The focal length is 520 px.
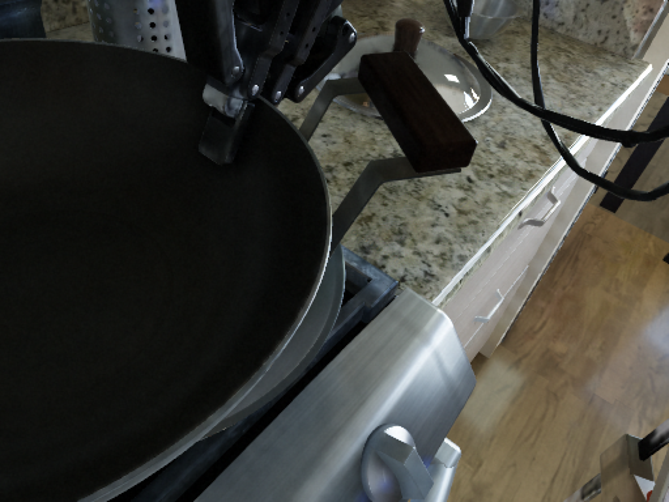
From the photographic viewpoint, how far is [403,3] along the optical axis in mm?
954

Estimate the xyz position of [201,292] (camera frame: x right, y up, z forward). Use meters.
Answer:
(-0.066, -0.020, 0.258)

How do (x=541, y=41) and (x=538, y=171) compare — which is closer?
(x=538, y=171)

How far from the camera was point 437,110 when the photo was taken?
0.711 ft

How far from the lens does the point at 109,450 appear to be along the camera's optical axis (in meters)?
0.191

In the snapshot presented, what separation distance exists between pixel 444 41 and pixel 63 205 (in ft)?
2.382

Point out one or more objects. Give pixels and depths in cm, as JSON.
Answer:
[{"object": "stove knob", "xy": [401, 471], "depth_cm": 32.0}]

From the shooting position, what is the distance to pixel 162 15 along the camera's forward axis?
58.1cm

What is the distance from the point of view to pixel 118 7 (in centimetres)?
56.3

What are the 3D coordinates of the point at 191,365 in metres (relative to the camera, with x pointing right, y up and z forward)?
(-0.062, -0.049, 0.224)

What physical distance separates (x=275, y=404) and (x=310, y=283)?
7.19 inches

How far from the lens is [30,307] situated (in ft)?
0.792

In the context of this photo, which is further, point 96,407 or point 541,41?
point 541,41

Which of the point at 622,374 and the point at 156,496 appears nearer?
the point at 156,496

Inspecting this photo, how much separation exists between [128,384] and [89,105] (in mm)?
177

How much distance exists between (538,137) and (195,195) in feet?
1.696

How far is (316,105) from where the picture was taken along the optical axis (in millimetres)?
259

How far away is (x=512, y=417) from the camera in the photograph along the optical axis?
1425 millimetres
